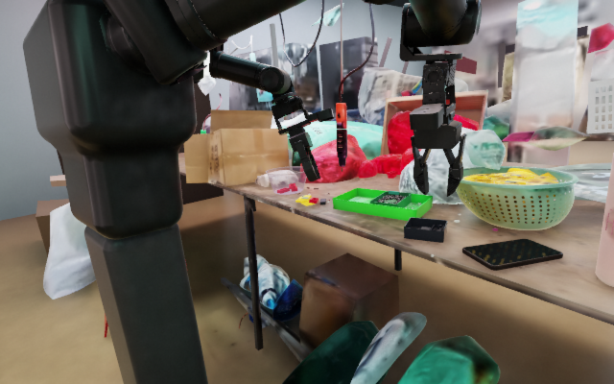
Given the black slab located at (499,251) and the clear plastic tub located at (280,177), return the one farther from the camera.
The clear plastic tub.
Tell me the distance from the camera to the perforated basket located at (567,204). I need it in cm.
About 66 centimeters.
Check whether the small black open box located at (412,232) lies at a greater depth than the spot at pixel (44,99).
Yes.
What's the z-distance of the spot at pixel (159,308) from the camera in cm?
About 63 centimeters.
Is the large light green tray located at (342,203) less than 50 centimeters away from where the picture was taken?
No.
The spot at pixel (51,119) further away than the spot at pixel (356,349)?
No.
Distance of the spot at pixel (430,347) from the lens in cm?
About 87 centimeters.
